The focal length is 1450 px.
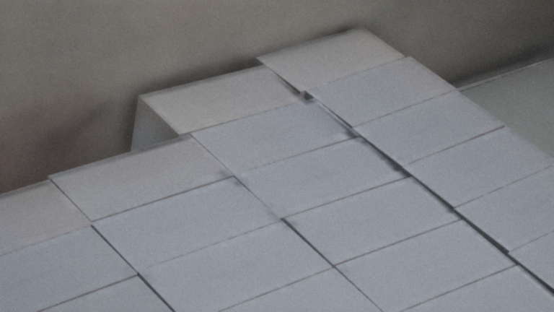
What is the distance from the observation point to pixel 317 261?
81.8 cm

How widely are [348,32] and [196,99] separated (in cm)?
15.7

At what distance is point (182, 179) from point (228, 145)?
0.05 meters

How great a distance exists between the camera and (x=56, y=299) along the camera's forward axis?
2.474 feet

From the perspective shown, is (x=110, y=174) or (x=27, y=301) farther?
(x=110, y=174)

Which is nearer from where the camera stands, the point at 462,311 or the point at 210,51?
the point at 462,311

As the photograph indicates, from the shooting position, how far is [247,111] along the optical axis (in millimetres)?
931

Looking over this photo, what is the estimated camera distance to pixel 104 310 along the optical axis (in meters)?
0.75

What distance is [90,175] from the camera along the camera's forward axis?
84.6cm

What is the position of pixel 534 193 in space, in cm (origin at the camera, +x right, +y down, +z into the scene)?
(16.2, 2.4, 91.2)

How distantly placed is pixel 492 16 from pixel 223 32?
28.4cm

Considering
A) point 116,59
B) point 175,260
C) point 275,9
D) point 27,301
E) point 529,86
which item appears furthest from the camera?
point 529,86

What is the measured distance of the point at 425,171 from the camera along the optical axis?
0.91m

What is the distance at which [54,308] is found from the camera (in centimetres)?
74.8

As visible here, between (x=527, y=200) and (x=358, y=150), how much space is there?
11.0 centimetres

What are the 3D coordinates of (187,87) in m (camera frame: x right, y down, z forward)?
(-0.058, -0.044, 0.942)

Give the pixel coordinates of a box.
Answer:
(170, 163)

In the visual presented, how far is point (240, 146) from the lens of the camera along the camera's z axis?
0.90m
